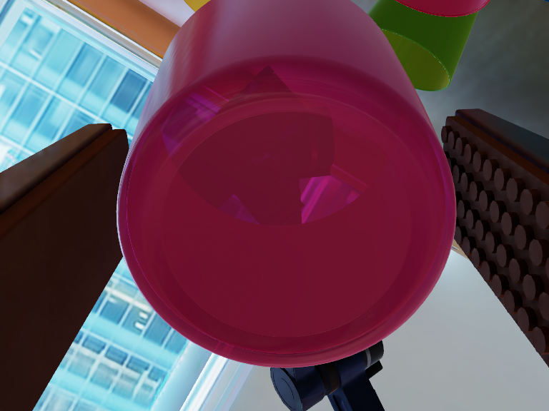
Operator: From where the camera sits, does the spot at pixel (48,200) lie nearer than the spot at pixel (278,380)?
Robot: yes
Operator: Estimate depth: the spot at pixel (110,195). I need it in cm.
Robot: 8 cm
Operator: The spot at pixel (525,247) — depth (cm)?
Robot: 6 cm
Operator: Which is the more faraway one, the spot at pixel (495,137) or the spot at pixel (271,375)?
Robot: the spot at pixel (271,375)
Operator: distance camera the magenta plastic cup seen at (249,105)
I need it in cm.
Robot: 7 cm
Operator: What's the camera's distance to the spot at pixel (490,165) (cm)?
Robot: 7 cm
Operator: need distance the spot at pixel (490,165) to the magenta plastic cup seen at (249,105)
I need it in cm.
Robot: 3 cm
